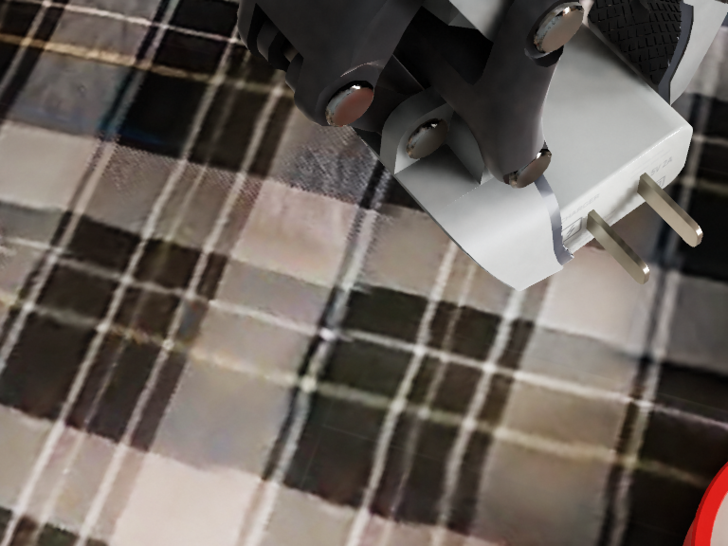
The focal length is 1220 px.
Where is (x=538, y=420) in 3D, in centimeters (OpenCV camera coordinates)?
(3.7, 3.1, 25.4)

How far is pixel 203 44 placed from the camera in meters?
0.308

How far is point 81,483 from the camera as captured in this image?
0.259 meters

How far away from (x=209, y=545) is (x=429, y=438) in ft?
0.166

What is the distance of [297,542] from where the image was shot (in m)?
0.248

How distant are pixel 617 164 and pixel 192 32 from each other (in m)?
0.132

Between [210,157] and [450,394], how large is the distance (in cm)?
8.4

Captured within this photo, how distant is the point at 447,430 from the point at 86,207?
0.103 meters

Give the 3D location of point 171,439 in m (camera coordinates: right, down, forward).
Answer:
(-0.041, 0.036, 0.261)

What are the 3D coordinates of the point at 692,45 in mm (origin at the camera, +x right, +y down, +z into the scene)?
(60, -42, 223)

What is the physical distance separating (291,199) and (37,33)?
3.41 inches

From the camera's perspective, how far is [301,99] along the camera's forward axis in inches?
6.55

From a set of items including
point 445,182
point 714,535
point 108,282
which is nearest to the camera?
point 445,182

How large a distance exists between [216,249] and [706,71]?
123 mm

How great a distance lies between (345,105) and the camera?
0.166 m

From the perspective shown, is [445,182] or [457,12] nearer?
[457,12]

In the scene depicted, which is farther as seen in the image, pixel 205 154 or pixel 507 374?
pixel 205 154

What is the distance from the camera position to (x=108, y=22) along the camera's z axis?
0.314m

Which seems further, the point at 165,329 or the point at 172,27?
the point at 172,27

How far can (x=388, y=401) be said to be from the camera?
0.260 m

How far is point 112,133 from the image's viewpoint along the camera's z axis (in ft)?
0.979

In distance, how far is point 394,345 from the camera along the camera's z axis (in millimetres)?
265

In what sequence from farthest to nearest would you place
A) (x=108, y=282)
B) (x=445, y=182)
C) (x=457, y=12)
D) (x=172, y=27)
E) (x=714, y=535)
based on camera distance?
(x=172, y=27) > (x=108, y=282) > (x=714, y=535) > (x=445, y=182) > (x=457, y=12)
